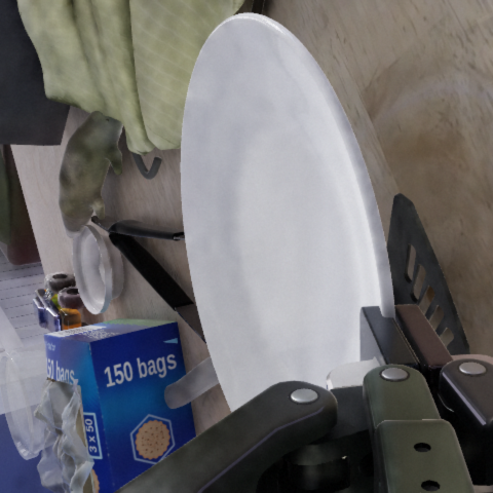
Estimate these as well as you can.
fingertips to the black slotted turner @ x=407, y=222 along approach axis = 0.085 m
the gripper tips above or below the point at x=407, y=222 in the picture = below
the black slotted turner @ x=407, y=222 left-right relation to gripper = right
